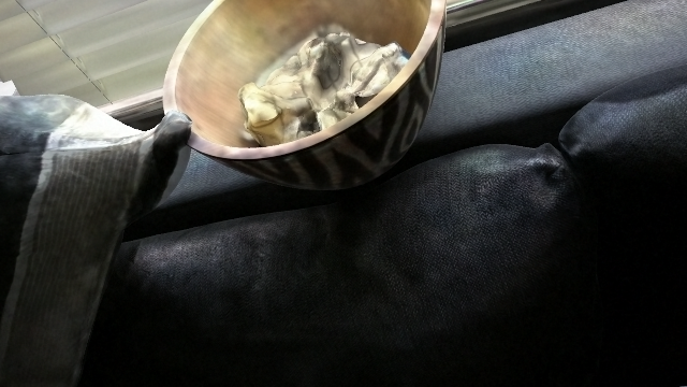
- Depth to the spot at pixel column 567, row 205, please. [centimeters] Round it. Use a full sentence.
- The spot at pixel column 567, row 205 is at a depth of 89 centimeters.
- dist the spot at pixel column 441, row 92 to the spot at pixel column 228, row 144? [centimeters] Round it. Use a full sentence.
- A string stretched from the spot at pixel column 441, row 92 to the spot at pixel column 228, row 144 would measure 24 centimeters.
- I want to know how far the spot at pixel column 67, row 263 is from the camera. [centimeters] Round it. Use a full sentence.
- The range from the camera to the spot at pixel column 67, row 263 is 92 centimeters.
